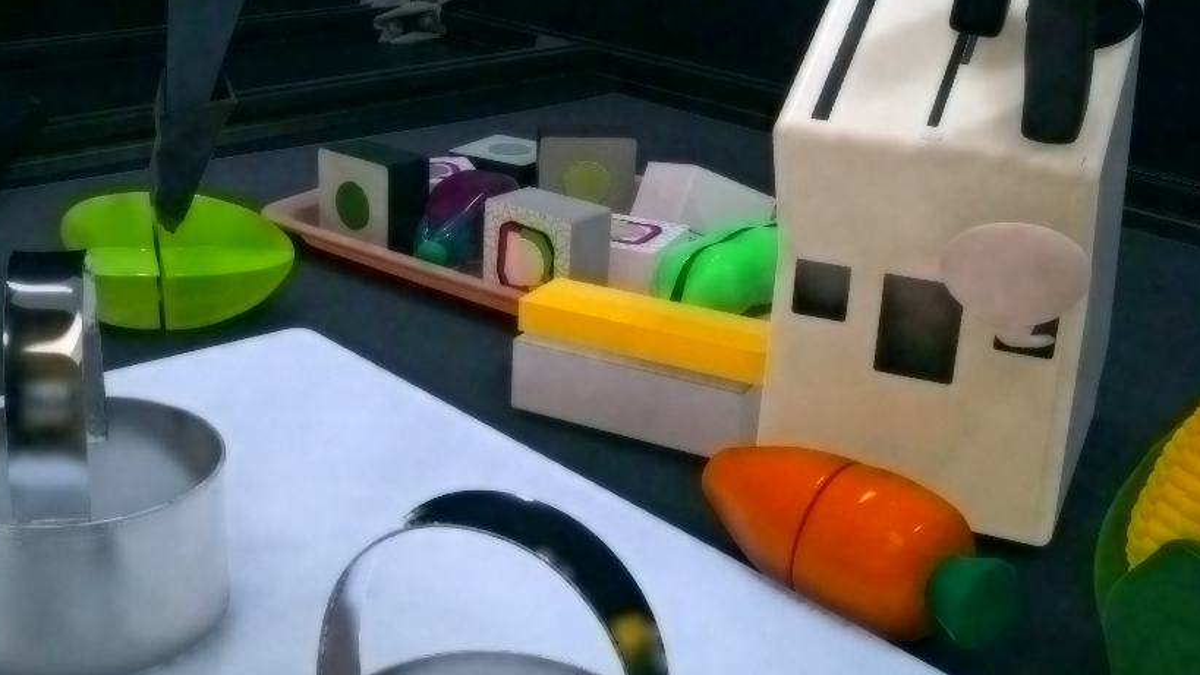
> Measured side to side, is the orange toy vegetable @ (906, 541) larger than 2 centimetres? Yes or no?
yes
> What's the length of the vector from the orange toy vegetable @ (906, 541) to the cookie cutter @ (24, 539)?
17.9 centimetres
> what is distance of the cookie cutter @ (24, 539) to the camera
30.4 centimetres
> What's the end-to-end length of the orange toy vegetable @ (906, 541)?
7.8 centimetres
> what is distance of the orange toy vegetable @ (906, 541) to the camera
33.6 centimetres
